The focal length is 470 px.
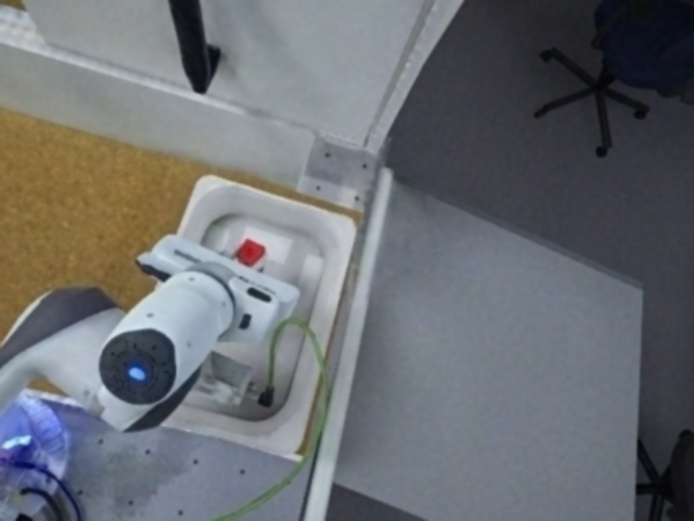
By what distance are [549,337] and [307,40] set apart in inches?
37.32

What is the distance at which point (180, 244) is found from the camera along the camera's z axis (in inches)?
24.41

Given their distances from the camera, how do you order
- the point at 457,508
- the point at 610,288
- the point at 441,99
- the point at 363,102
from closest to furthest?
the point at 363,102 → the point at 457,508 → the point at 610,288 → the point at 441,99

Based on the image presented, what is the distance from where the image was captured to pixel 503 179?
7.308 feet

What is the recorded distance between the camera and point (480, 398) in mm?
1099

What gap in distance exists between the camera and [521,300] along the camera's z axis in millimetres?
1185

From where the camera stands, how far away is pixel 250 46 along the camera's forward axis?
59.0cm

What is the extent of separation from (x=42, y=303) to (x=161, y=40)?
1.218 ft

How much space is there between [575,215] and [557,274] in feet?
3.895

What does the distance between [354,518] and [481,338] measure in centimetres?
100.4

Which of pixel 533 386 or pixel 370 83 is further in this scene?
pixel 533 386

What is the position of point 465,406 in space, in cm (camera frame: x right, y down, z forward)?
(27.7, 34.1, 108.8)

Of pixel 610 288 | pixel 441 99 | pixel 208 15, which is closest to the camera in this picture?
pixel 208 15

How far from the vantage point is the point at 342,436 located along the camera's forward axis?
1022mm

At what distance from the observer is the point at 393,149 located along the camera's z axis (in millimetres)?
2166

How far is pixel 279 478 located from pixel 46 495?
17.13 inches

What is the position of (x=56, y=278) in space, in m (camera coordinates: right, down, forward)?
(-0.516, 0.032, 0.825)

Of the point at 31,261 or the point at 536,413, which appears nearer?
the point at 31,261

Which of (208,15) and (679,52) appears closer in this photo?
(208,15)

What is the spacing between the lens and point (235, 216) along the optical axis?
91.0 centimetres

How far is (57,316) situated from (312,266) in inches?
19.83

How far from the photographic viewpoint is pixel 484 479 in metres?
1.051

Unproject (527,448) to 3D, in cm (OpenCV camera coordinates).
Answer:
(42.3, 43.9, 108.7)
